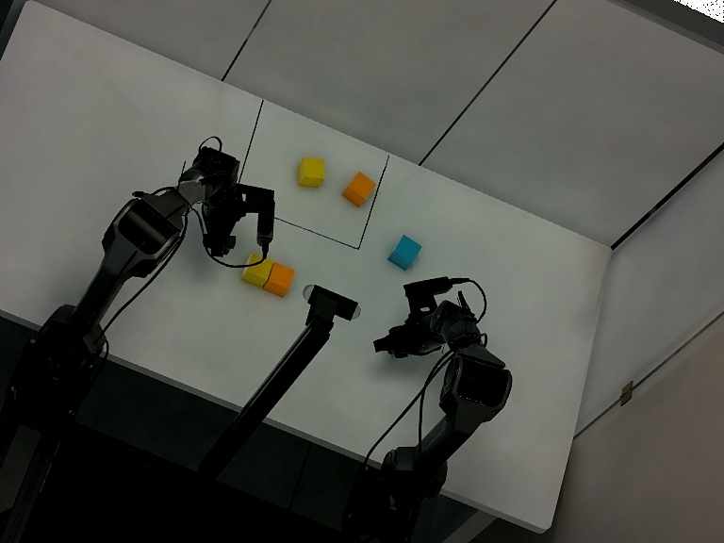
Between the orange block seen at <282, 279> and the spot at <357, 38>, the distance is forty-five centimetres.
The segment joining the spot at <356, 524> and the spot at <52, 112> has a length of ninety-two centimetres.
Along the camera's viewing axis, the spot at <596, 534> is four hundred fifteen centimetres out.
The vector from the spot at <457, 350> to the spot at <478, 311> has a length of fifty centimetres.
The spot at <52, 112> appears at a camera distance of four hundred twenty-five centimetres.
